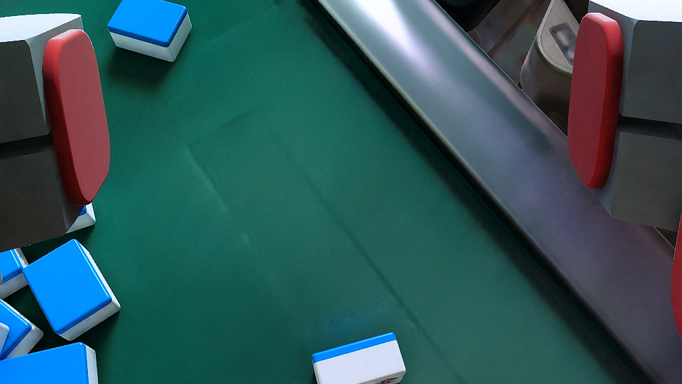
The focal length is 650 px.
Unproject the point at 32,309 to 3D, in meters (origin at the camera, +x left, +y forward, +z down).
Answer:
(0.182, 0.384, 0.069)

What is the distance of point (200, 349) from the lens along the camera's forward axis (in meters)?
0.375

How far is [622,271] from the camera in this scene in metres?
0.387

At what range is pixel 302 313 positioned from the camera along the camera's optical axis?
1.262ft

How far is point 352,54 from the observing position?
1.524 ft

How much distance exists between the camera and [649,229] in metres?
0.403

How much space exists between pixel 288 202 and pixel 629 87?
320 mm

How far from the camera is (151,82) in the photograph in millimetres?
453

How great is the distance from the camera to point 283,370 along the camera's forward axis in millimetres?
371

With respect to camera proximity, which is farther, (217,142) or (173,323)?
(217,142)

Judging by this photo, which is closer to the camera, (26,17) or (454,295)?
(26,17)

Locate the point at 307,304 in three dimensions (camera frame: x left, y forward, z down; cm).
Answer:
(2.0, 38.7, 6.7)

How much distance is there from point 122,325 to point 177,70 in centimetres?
18.1

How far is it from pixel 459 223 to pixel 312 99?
132 millimetres

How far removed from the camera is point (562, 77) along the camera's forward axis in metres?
0.817

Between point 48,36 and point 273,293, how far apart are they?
29.0cm

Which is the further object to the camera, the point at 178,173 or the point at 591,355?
the point at 178,173
